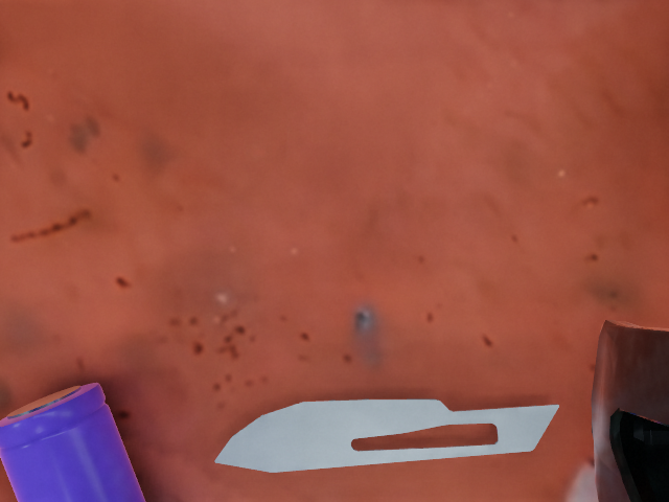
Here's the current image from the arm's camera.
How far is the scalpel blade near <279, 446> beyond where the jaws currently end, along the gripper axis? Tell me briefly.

About 3.1 cm.

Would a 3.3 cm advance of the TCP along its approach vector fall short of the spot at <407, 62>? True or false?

True.

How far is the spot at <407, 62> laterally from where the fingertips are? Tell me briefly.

My estimate is 2.0 cm to the right.

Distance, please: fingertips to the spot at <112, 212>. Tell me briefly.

5.4 cm.

